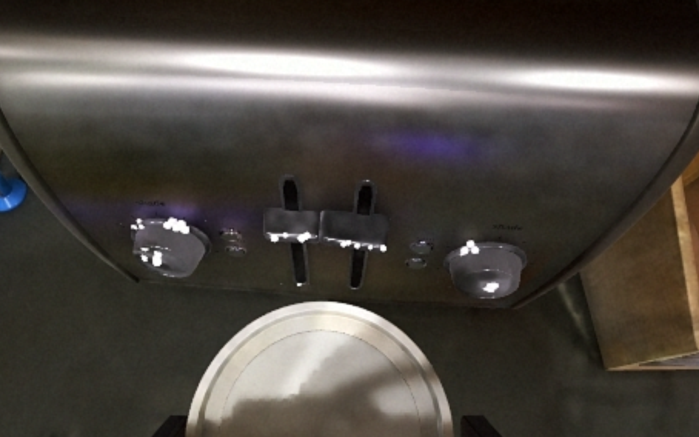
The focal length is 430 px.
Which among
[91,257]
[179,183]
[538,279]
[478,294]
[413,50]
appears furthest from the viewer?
[91,257]

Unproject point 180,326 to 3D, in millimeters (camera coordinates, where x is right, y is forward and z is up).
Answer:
(-125, 306, -81)

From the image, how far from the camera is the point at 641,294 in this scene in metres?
0.269

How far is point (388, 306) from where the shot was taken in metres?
0.319

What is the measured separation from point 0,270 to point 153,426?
18.0 cm

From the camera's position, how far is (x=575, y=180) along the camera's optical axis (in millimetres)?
178

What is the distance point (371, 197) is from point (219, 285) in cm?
15.5

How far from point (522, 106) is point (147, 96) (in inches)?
5.51

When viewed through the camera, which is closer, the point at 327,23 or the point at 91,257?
the point at 327,23

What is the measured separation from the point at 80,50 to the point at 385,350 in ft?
0.502

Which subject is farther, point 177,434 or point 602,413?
point 602,413

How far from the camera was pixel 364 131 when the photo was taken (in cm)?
16.8

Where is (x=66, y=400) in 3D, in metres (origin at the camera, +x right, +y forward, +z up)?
(-0.195, 0.279, -0.126)

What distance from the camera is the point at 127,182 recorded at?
0.627 feet

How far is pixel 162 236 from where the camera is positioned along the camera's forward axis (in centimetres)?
20.8

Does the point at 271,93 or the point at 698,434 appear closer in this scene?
the point at 271,93

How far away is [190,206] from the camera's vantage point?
0.205 meters

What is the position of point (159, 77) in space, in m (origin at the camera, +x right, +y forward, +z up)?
(-0.071, 0.159, 0.052)

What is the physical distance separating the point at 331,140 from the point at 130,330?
0.764 feet

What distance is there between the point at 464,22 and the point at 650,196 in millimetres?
104

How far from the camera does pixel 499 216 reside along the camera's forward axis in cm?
19.7

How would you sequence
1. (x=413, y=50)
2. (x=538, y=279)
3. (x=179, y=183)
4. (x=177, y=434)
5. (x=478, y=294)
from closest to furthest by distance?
(x=177, y=434) → (x=413, y=50) → (x=179, y=183) → (x=478, y=294) → (x=538, y=279)

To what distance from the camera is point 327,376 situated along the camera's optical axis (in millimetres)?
128
